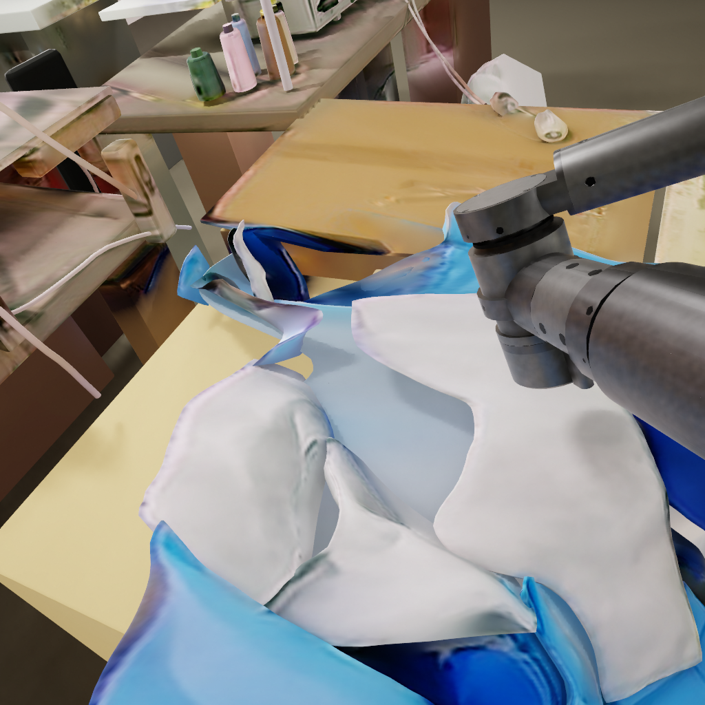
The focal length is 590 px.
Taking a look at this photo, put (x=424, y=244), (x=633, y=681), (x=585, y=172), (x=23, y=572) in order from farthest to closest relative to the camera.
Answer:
(x=424, y=244), (x=23, y=572), (x=633, y=681), (x=585, y=172)

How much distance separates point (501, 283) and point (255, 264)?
47.4cm

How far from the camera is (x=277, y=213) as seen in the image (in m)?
0.832

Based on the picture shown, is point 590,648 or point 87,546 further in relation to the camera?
point 87,546

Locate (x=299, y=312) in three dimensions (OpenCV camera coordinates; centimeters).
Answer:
(-5.3, -4.0, 58.1)

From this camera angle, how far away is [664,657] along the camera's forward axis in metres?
0.394

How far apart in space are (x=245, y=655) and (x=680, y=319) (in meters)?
0.302

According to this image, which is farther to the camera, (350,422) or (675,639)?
(350,422)

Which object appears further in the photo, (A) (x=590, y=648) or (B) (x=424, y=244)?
(B) (x=424, y=244)

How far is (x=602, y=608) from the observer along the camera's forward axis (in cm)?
38.6

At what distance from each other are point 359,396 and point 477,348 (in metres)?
0.120

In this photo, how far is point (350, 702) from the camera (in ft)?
1.115

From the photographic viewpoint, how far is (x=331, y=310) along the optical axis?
684 millimetres

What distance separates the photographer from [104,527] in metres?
0.609

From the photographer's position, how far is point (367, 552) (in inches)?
15.52

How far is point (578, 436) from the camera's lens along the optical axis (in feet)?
1.365

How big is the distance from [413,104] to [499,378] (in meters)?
0.722

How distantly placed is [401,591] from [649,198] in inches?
23.15

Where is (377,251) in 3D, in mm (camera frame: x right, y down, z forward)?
(31, -125, 729)

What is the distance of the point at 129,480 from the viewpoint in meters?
0.649

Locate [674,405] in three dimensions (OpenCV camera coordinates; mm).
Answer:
(109, 18, 198)

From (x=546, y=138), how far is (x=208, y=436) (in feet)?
2.195

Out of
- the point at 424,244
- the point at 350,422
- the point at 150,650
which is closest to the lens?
the point at 150,650
